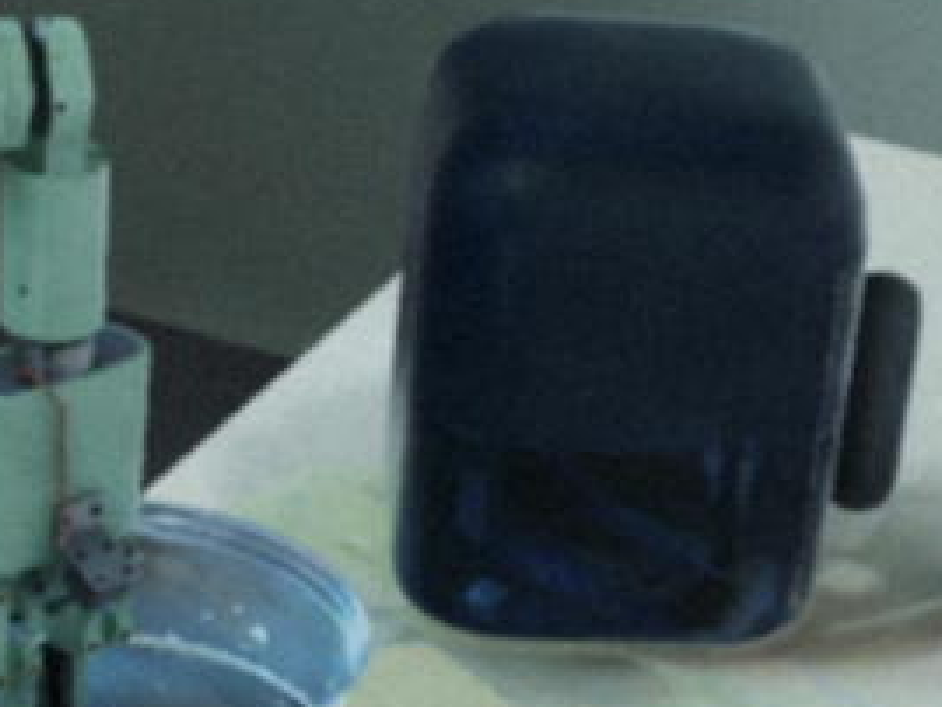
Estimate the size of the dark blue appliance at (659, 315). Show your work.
True size ≈ 36.2 cm
Endpoints: (629, 643), (687, 21)
Size in the image = √((687 − 629)² + (643 − 21)²) = 625 px
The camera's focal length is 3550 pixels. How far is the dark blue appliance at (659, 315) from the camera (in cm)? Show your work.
Distance = focal length × true size / size in the image = 3550 × 36.2 / 625 = 205.6 cm
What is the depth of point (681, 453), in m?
1.99
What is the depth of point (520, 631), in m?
2.02
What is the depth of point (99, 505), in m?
1.65
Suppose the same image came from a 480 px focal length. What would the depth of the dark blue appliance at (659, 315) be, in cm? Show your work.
Distance = focal length × true size / size in the image = 480 × 36.2 / 625 = 27.8 cm
